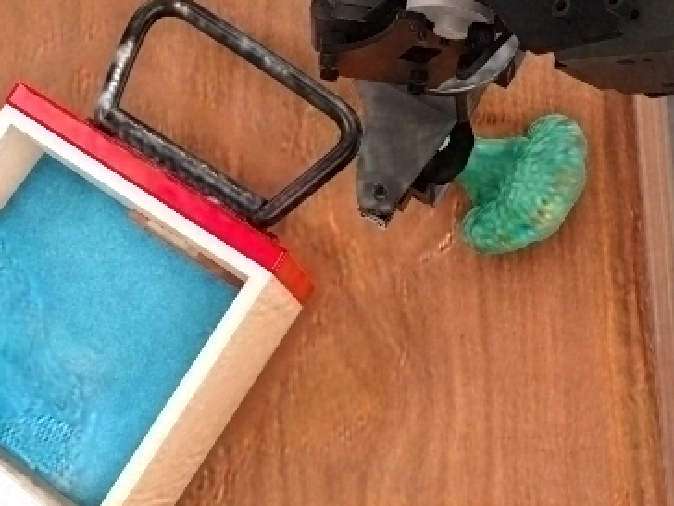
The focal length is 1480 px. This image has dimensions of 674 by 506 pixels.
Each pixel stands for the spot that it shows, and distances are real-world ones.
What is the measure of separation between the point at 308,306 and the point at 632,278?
120mm

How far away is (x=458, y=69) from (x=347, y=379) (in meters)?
0.22

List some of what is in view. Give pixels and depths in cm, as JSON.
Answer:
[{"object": "green toy broccoli", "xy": [504, 217], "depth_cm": 54.3}, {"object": "drawer", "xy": [215, 206], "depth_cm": 48.9}]

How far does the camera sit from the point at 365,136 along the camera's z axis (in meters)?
0.45

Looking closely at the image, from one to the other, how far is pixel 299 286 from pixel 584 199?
11.4 centimetres

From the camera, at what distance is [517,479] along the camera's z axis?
0.55 meters

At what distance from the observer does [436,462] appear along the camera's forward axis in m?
0.55

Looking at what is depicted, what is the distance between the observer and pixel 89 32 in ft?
1.94

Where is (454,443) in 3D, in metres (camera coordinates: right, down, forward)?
(0.043, 0.071, 0.554)

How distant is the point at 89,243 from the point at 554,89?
185mm

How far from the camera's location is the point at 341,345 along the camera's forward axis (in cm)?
56.3

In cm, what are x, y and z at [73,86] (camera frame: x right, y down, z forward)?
(-10.6, -6.7, 58.9)

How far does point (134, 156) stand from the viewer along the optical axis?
0.49 m

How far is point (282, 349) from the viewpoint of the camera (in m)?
0.56

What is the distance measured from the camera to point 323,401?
0.56 m
